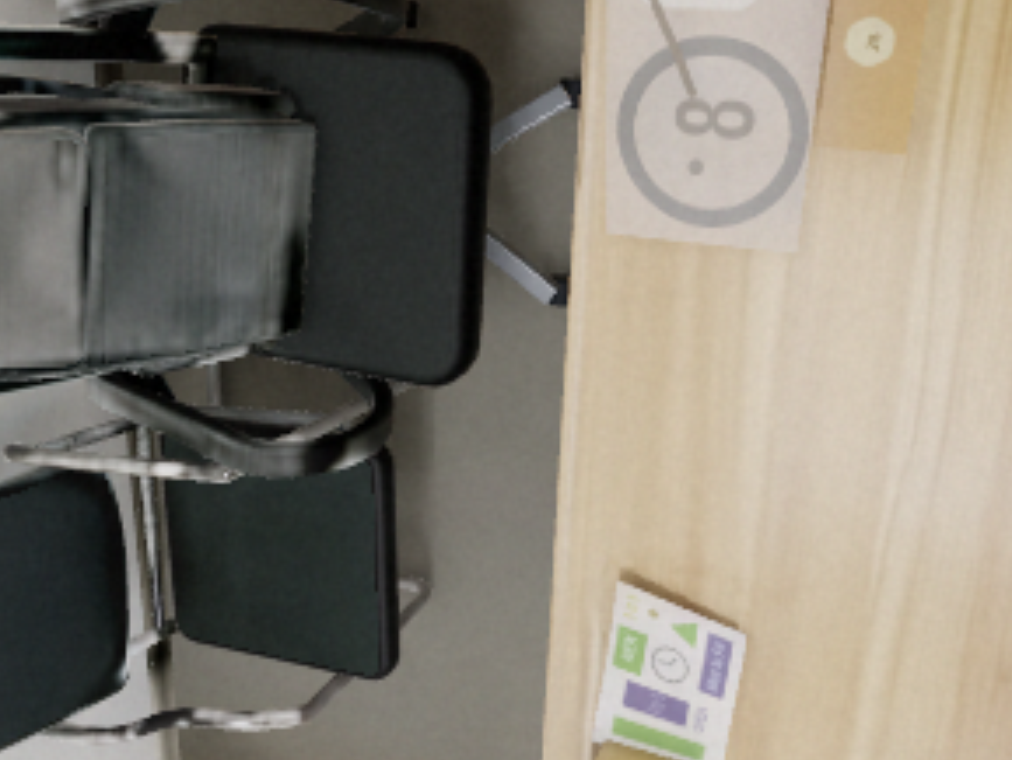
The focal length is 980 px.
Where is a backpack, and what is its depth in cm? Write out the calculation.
Pixel: (75, 246)
Edge pixels: (89, 84), (89, 371)
Apparent size = 371 - 84 = 287 px
Physical size ~ 33.3 cm
Depth = focal length * physical size / apparent size = 980 * 33.3 / 287 = 113.7 cm
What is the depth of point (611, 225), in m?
0.890
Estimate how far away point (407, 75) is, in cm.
128.0
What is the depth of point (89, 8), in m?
1.171
